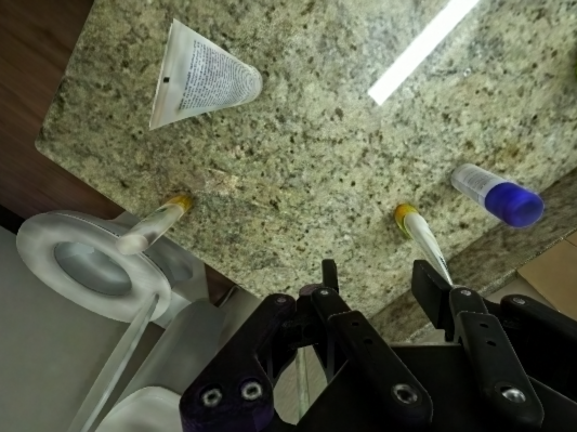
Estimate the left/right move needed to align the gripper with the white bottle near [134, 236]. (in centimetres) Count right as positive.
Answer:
-22.3
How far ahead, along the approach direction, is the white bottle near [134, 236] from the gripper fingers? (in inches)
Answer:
4.4
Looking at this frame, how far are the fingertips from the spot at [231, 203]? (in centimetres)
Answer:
27.5
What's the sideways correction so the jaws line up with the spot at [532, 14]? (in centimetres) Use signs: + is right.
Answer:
+19.1
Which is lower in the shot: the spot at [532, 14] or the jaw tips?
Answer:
The jaw tips.
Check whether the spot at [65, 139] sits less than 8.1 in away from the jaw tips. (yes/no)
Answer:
No.
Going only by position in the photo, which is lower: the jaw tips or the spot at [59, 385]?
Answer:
The spot at [59, 385].
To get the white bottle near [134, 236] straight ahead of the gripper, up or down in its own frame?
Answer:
down
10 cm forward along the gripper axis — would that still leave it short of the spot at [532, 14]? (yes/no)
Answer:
Yes.
